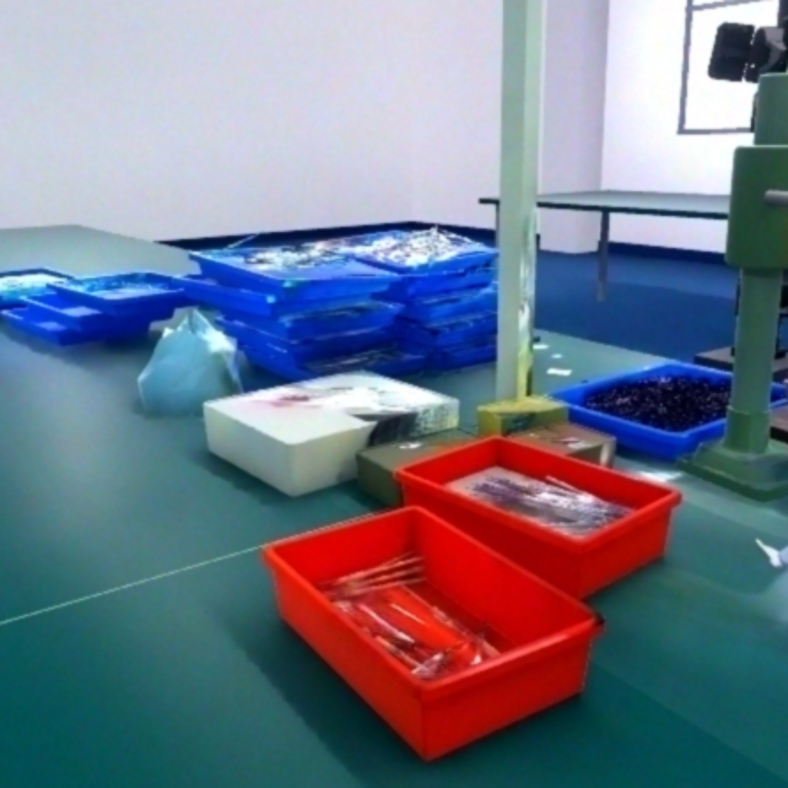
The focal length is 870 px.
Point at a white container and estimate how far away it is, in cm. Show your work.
Location: (254, 438)
Edge pixels: (218, 455), (458, 405)
Size in pixels = √((458 − 218)² + (455 − 405)²) = 245 px
True size ≈ 27.6 cm
Depth = focal length × true size / size in pixels = 870 × 27.6 / 245 = 98.0 cm
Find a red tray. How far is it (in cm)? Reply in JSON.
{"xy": [489, 691], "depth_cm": 50.6}
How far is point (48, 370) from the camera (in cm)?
139.7
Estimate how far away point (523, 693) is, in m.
0.523
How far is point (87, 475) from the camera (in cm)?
94.6
